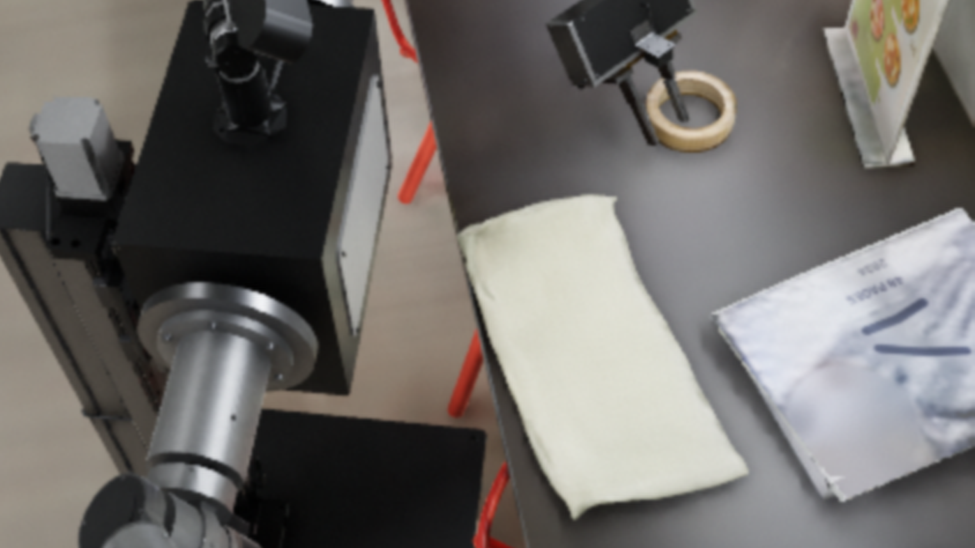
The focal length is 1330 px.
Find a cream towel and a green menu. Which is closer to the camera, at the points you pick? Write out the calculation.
Cream towel: at (650, 419), depth ≈ 134.3 cm
Green menu: at (881, 68), depth ≈ 149.5 cm
Comparison: 134.3 < 149.5
Closer to the camera: cream towel
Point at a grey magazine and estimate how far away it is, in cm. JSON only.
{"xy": [853, 345], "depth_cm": 134.4}
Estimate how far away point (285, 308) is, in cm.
110.7
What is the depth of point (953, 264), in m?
1.386
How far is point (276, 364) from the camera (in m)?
1.145
